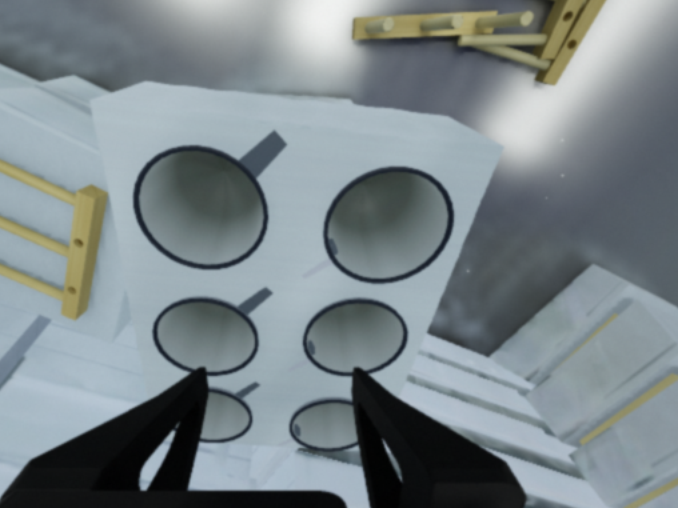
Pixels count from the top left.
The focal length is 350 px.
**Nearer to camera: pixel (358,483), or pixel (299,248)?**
pixel (299,248)

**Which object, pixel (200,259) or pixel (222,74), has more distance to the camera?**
pixel (222,74)

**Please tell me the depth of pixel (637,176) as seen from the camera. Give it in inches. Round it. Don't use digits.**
twenty inches

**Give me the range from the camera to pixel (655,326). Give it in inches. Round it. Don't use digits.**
eighteen inches

